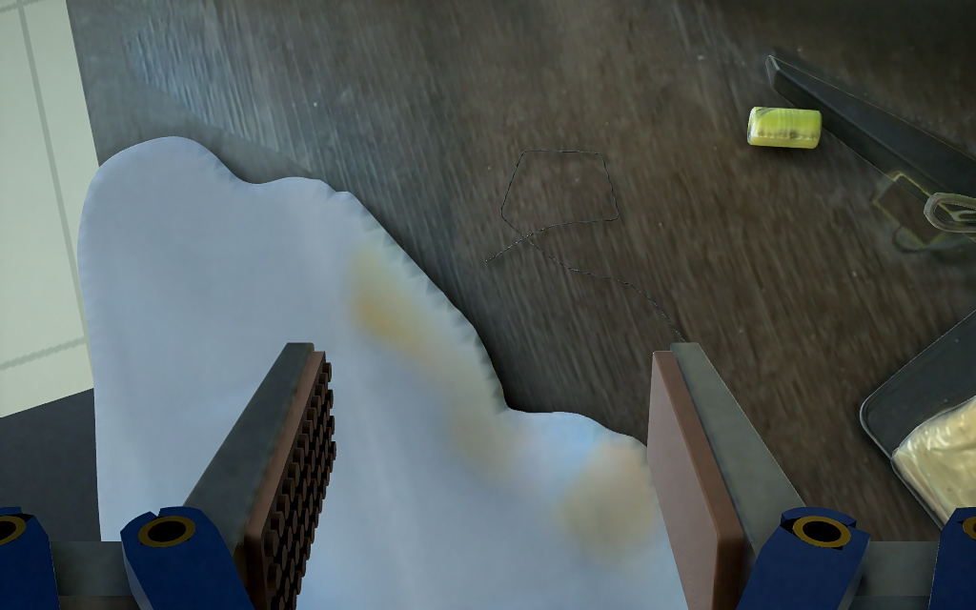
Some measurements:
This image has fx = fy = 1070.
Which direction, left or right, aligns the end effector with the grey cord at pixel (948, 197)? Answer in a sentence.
Relative to my fingers, the grey cord at pixel (948, 197) is on my right.
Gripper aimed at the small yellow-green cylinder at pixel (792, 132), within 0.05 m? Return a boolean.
false
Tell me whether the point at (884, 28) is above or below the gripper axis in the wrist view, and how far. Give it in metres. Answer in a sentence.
Seen from the wrist camera, the point at (884, 28) sits off the gripper axis vertically, at 0.032 m up.
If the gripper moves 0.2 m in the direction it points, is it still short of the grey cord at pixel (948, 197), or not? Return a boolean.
false
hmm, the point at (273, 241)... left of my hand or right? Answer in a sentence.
Aligning the TCP with the point at (273, 241) requires a shift to the left.
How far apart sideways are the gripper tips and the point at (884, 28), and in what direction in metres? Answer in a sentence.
The side-to-side move that centers the gripper on the point at (884, 28) is 0.140 m right.
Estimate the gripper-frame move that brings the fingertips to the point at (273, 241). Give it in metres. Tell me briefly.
You'd move 0.075 m left, 0.036 m down and 0.191 m forward.
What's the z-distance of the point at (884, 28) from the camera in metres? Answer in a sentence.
The point at (884, 28) lies at roughly 0.380 m from the camera.
